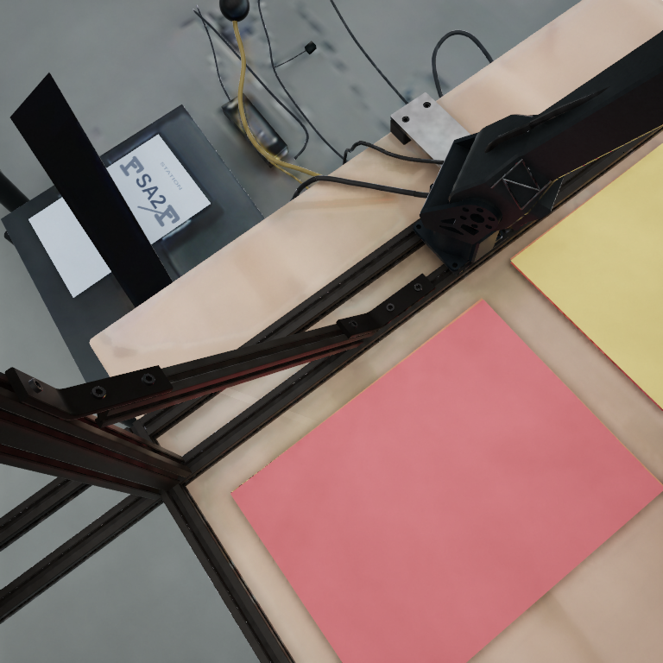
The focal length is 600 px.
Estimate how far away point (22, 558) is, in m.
1.338
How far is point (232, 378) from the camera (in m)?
0.449
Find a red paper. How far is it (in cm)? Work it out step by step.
Location: (457, 459)
Edge pixels: (307, 609), (580, 400)
Apparent size = √((580 − 307)² + (609 − 400)²) = 344 px
Physical size ≈ 30.5 cm
Distance = focal length × physical size / apparent size = 600 × 30.5 / 344 = 53.2 cm
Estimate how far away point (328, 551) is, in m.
0.521
